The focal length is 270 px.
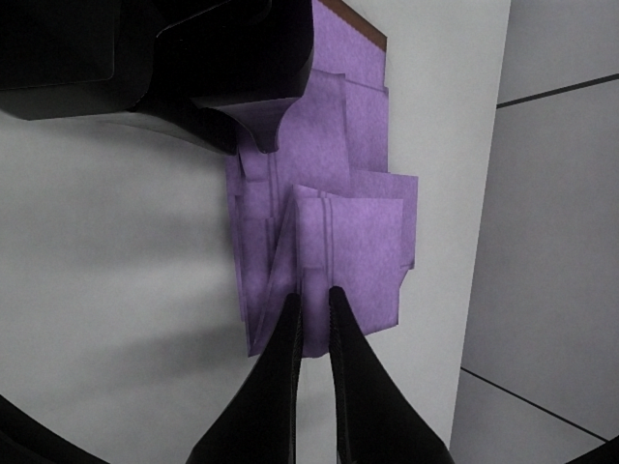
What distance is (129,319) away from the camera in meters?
0.15

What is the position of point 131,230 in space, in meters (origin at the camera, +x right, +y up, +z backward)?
(-0.099, 0.001, -0.150)

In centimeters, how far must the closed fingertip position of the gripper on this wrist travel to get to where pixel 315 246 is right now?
2.8

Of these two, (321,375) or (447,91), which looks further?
(447,91)

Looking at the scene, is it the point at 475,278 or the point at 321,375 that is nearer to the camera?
the point at 321,375

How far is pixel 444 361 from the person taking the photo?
0.36 metres

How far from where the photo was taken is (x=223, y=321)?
18.5 cm

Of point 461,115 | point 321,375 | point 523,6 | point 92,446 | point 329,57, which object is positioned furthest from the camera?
point 523,6

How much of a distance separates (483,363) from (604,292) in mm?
181

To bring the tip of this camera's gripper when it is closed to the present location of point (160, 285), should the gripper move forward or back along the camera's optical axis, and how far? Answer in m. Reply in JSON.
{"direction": "forward", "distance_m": 0.035}

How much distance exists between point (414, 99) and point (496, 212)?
0.23 m

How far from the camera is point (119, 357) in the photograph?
15.3 cm

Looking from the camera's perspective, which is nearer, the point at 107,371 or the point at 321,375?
the point at 107,371

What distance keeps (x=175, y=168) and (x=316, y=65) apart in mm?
126

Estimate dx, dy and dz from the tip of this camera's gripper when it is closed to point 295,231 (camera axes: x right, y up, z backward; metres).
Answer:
(-0.009, 0.034, -0.009)

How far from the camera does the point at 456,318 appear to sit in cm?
36.5

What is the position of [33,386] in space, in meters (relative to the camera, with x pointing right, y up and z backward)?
(-0.137, -0.077, -0.134)

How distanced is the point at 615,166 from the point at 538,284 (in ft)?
0.51

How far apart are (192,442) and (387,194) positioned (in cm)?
22.8

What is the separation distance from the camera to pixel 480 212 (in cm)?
37.2

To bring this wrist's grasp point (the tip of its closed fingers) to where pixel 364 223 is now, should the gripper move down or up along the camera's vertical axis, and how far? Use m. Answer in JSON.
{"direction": "up", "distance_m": 0.039}

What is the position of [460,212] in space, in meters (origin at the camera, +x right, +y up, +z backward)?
(0.193, 0.025, -0.344)

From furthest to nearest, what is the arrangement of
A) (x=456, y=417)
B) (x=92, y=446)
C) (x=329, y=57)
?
(x=456, y=417) > (x=329, y=57) > (x=92, y=446)

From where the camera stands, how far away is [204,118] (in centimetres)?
9.0

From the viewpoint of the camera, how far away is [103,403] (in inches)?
5.95

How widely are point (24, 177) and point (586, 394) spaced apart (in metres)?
0.54

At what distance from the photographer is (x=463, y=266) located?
36.1 cm
